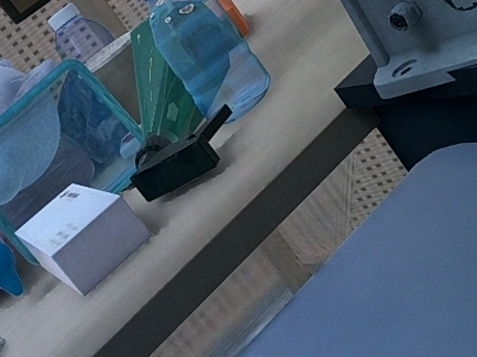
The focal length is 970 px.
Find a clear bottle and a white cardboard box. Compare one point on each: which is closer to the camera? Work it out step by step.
Clear bottle: pixel (214, 64), depth: about 73.7 cm
White cardboard box: pixel (76, 229), depth: about 63.6 cm
Depths: 63.6 < 73.7
Closer: white cardboard box
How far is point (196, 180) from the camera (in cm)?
69.0
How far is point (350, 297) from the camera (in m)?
0.348
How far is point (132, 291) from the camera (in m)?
0.584
